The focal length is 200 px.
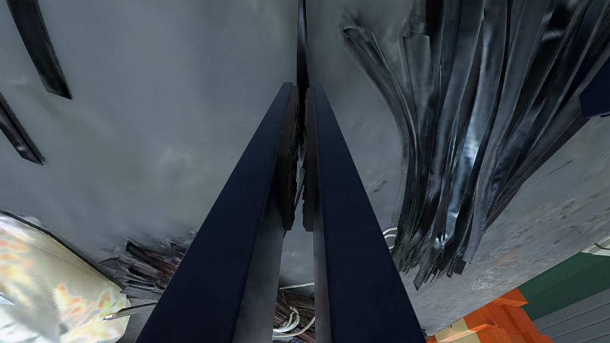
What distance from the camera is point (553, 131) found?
0.11 m

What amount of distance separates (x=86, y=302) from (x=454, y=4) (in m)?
0.31

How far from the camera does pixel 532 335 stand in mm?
1032

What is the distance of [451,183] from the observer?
125mm

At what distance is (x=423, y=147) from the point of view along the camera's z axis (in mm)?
117

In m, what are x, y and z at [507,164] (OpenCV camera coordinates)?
(0.116, -0.004, 0.115)

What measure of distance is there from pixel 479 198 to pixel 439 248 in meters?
0.05

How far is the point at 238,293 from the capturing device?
0.02m

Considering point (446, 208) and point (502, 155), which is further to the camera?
point (446, 208)

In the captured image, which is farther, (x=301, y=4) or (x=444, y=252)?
(x=444, y=252)

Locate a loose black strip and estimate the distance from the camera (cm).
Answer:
(21,146), 10.6 cm

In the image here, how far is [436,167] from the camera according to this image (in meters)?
0.12

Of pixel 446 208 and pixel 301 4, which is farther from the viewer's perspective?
pixel 446 208

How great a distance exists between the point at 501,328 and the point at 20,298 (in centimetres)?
158.5

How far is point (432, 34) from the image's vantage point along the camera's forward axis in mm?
84

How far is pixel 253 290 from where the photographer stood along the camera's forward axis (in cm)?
2.2

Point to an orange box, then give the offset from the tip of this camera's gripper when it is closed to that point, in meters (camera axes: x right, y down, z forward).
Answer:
[521, 327], offset (1.129, 0.835, 0.957)

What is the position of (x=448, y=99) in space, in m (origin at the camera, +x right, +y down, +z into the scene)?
(0.067, -0.034, 0.094)
